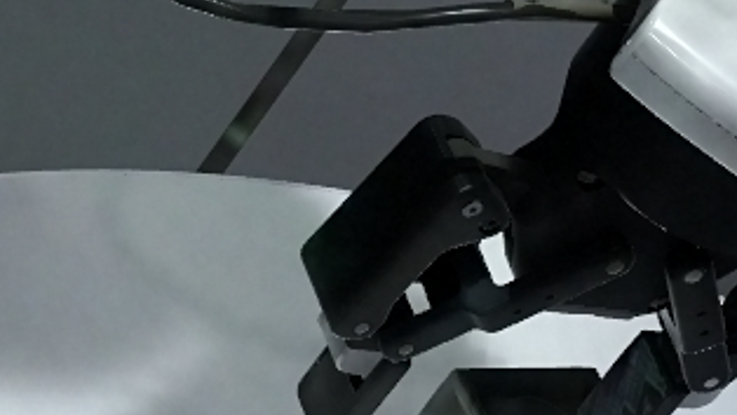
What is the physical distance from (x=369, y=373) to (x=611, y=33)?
0.372 ft

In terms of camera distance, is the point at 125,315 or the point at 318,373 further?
the point at 125,315

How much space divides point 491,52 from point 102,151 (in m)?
0.226

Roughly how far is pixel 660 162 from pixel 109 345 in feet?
1.117

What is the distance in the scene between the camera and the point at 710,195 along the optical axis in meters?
1.427

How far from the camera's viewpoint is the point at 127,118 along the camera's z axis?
9.205 ft

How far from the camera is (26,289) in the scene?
5.662 ft

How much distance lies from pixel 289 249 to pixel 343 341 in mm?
330

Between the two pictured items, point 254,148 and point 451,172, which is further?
point 254,148

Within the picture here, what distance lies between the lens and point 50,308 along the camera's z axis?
1.725 metres

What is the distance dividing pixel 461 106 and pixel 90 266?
38.81 inches

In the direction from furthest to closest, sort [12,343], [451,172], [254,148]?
[254,148], [12,343], [451,172]

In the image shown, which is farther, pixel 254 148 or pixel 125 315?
pixel 254 148

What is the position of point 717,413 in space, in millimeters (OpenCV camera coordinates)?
(111, 66, 1854)

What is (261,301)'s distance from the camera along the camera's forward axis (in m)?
1.777

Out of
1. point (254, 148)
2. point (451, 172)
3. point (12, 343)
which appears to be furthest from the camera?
point (254, 148)

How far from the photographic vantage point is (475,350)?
181.3 cm

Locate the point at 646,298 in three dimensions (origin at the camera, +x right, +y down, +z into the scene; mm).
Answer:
(72, 24, 1492)

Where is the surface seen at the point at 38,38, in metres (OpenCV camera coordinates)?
(-0.160, -0.082, 2.806)

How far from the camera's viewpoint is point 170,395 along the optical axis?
1.726m

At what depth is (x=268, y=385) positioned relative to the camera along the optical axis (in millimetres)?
1752

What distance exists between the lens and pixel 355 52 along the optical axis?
273.4 centimetres

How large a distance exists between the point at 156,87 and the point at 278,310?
1.019 m
